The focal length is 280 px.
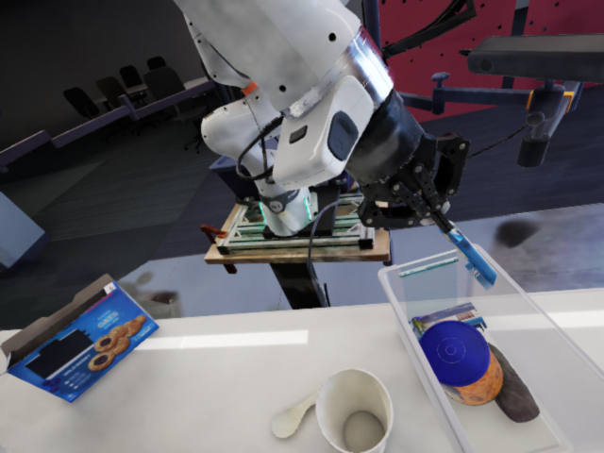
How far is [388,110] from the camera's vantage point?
0.22 m

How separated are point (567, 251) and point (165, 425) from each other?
1901 millimetres

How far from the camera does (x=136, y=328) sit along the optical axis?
0.60m

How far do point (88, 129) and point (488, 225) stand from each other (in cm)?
201.2

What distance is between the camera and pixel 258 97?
652 mm

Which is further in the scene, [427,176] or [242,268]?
[242,268]

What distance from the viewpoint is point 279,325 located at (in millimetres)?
566

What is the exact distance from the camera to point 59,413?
54.2 cm

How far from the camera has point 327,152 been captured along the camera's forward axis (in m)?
0.18

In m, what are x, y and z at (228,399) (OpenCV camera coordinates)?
(-0.124, 0.295, 0.481)

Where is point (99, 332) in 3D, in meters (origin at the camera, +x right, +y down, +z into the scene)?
(-0.395, 0.207, 0.551)

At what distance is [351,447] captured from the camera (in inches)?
15.14

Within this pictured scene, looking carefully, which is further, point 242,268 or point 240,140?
point 242,268

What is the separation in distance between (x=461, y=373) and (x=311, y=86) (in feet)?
1.21

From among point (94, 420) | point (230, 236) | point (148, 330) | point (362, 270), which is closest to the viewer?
point (94, 420)

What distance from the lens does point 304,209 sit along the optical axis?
84.2 cm

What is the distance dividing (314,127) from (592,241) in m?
1.99
